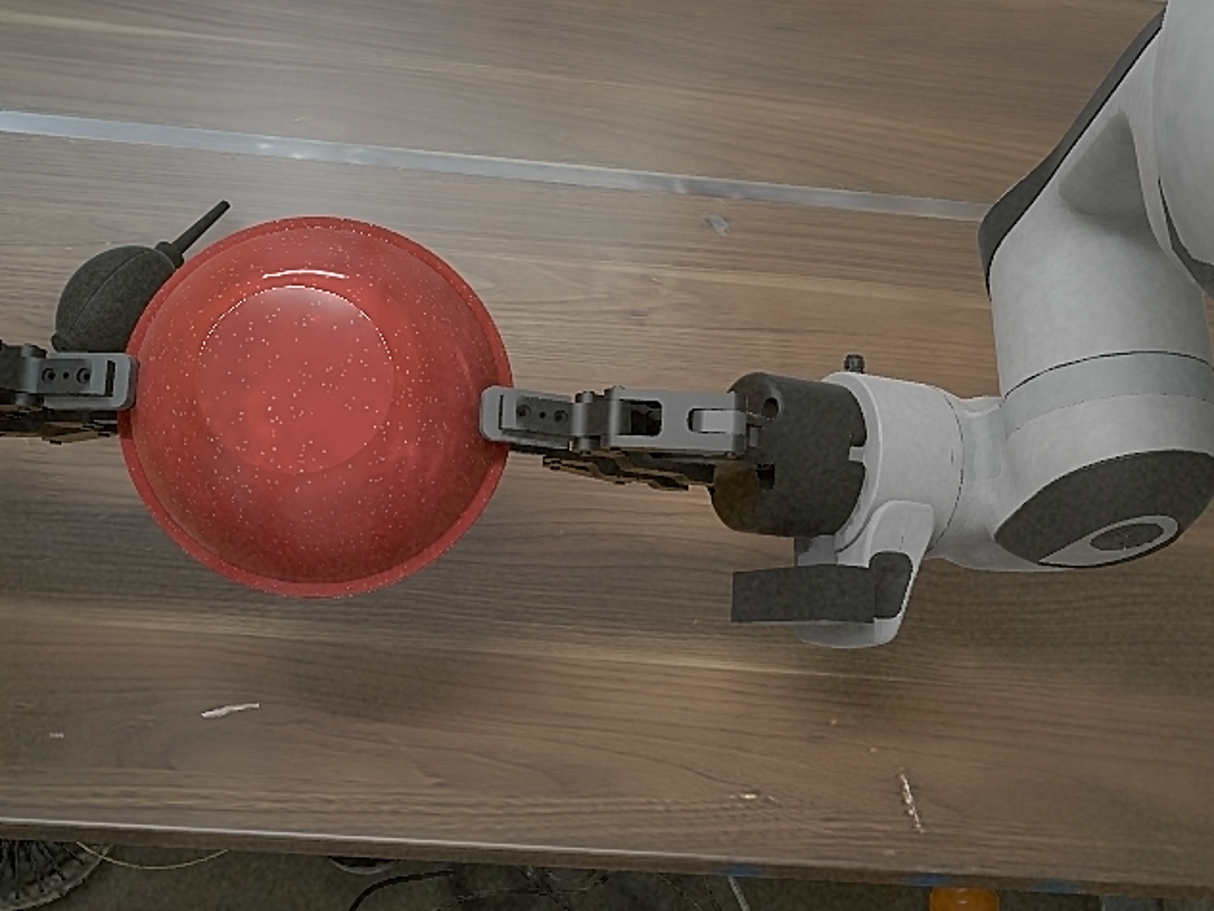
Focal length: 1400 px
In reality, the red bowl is 133 mm wide.
